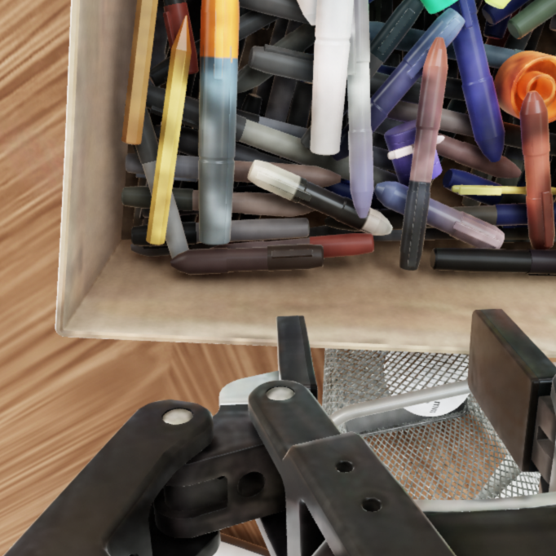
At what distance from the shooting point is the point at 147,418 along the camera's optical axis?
118 millimetres

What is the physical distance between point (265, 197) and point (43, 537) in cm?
20.2

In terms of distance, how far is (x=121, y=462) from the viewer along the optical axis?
0.106 m

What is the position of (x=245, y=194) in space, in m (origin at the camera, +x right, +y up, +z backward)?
(-0.013, 0.034, -0.280)

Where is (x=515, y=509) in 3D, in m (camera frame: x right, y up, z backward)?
(0.034, -0.033, -0.098)

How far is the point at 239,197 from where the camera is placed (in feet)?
0.915

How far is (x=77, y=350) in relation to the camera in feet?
1.143

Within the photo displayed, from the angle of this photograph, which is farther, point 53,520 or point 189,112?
point 189,112

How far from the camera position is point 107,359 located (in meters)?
0.351

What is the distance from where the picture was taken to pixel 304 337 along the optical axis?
154 millimetres

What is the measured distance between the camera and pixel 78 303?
0.251 m

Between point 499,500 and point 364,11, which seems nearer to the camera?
point 499,500

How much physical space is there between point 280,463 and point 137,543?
0.024 m

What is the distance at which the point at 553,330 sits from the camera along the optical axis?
250mm

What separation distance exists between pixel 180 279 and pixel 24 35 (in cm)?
12.6

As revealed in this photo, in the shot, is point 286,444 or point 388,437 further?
point 388,437

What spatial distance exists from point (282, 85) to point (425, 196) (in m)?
0.076
